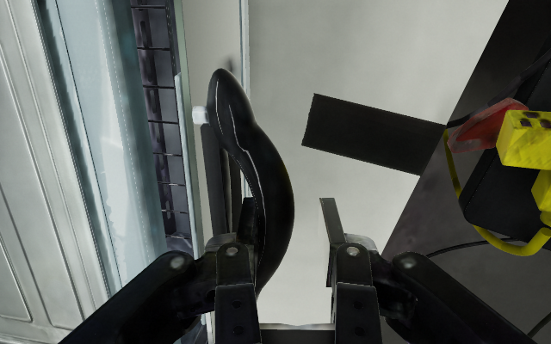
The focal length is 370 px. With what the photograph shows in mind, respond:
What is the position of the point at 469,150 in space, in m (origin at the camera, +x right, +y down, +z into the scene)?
(0.152, -0.017, 0.292)

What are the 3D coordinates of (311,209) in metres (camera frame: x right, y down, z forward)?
(0.036, 0.037, 0.372)

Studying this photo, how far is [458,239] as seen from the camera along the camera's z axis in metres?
1.205

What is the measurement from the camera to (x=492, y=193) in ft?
1.065

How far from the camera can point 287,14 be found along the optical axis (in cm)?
29.8

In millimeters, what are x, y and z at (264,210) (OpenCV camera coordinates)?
(-5, 16, 159)

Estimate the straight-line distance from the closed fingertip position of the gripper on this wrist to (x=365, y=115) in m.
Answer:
0.173

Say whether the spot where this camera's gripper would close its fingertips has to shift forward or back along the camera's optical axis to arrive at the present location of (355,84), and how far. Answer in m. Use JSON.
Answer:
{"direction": "forward", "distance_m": 0.133}

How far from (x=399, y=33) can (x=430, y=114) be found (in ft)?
0.234

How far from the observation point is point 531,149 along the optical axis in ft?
0.836

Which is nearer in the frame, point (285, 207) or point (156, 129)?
point (285, 207)

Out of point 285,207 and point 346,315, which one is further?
point 285,207

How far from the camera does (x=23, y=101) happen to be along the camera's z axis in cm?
14.8

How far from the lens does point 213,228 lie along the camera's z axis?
0.549 feet

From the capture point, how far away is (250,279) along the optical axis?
0.119 metres

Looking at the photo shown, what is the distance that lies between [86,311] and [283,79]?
0.737 ft

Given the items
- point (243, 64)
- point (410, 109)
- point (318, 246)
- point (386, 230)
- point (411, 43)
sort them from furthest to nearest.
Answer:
point (318, 246) > point (386, 230) > point (410, 109) > point (411, 43) > point (243, 64)

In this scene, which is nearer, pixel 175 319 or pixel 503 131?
pixel 175 319

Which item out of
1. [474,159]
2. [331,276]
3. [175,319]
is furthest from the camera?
[474,159]

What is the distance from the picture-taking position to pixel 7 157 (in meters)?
0.162

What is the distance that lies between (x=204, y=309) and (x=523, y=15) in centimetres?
108.6

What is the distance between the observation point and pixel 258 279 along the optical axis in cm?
17.9

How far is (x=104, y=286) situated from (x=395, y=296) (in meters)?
0.127

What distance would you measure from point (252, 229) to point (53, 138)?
8.3 centimetres

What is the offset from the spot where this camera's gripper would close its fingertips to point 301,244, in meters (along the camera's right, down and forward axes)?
(0.022, 0.056, 0.216)

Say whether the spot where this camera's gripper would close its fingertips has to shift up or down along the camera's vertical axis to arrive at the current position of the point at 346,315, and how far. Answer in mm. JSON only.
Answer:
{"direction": "down", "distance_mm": 18}
